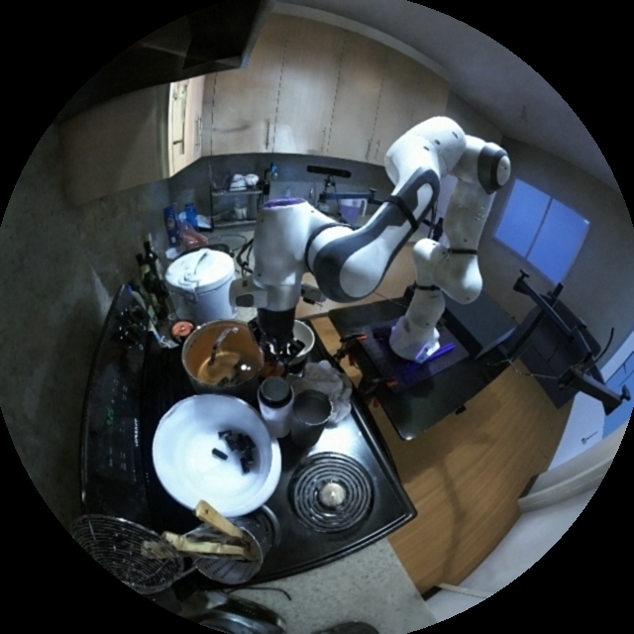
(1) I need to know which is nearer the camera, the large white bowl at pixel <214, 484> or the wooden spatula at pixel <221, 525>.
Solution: Should be the wooden spatula.
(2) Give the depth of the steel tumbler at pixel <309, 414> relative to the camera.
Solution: I'd estimate 52.8 cm.
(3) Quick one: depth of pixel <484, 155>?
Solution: It's roughly 26.6 cm from the lens.
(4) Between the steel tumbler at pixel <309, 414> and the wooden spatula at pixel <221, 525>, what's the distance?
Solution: roughly 34.9 cm
